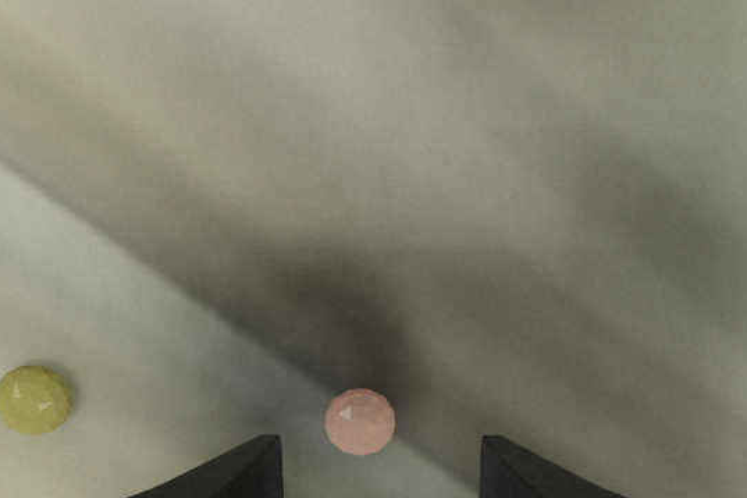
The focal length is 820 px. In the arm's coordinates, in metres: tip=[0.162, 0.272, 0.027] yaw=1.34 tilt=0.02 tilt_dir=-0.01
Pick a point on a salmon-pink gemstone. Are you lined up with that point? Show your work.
Salmon-pink gemstone: at (355, 434)
Where the gripper would land: (381, 420)
Offset right in the picture ≈ -0.004 m
Offset up in the picture ≈ -0.002 m
Picture right, in the arm's axes = (cos(yaw), sin(yaw)) = (cos(1.34), sin(1.34)) = (0.229, 0.973)
Picture up, in the arm's axes = (-sin(yaw), cos(yaw)) = (-0.973, 0.229)
Move = offset right × picture right + offset up × picture up = -0.004 × (0.229, 0.973) + (-0.002) × (-0.973, 0.229) = (0.001, -0.004) m
Target = tip + move = (0.162, 0.272) + (0.001, -0.004) = (0.163, 0.268) m
Distance to move = √(0.001² + (-0.004)²) = 0.004 m
Lined up (within 0.02 m)? 0.004 < 0.02, so yes
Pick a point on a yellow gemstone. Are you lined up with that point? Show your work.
Yellow gemstone: at (24, 406)
Where the gripper would land: (381, 420)
Offset right in the picture ≈ -0.053 m
Offset up in the picture ≈ 0.004 m
Picture right, in the arm's axes = (cos(yaw), sin(yaw)) = (cos(1.34), sin(1.34)) = (0.229, 0.973)
Picture up, in the arm's axes = (-sin(yaw), cos(yaw)) = (-0.973, 0.229)
Move = offset right × picture right + offset up × picture up = -0.053 × (0.229, 0.973) + 0.004 × (-0.973, 0.229) = (-0.016, -0.051) m
Target = tip + move = (0.162, 0.272) + (-0.016, -0.051) = (0.146, 0.221) m
Distance to move = √((-0.016)² + (-0.051)²) = 0.053 m
Lined up (within 0.02 m)? 0.053 ≥ 0.02, so no
